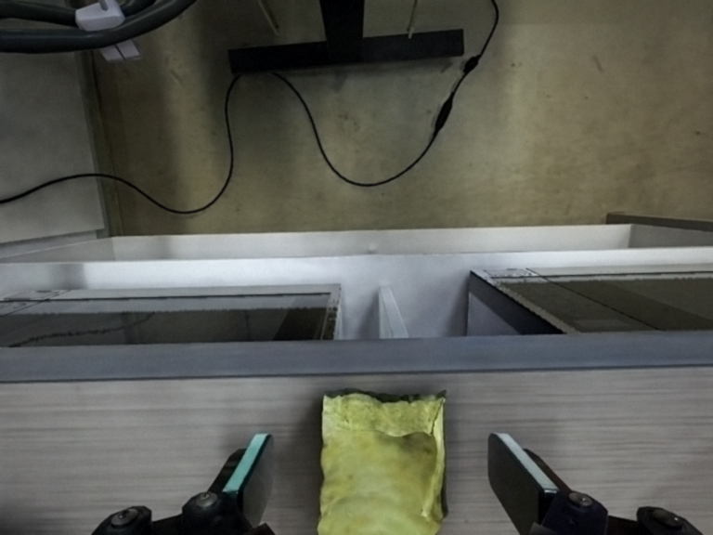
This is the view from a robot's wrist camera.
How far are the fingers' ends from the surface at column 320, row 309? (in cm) approximately 29.3 centimetres
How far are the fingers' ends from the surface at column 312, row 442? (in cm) approximately 3.1 centimetres
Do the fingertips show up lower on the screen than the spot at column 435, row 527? no
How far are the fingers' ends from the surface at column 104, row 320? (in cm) approximately 41.1 centimetres
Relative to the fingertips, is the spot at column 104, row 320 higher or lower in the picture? higher
